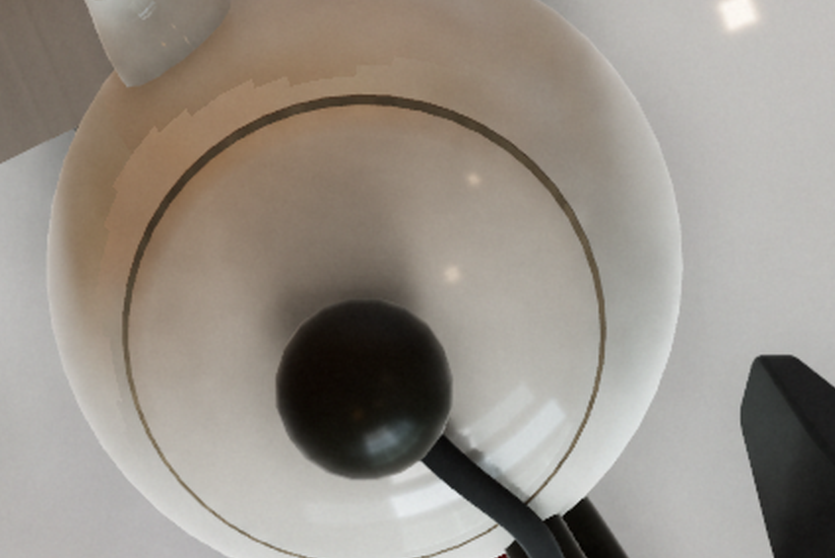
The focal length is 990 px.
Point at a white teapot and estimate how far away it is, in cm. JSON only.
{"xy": [455, 56], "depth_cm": 10.3}
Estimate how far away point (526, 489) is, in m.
0.100
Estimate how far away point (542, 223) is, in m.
0.096
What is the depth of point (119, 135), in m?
0.109
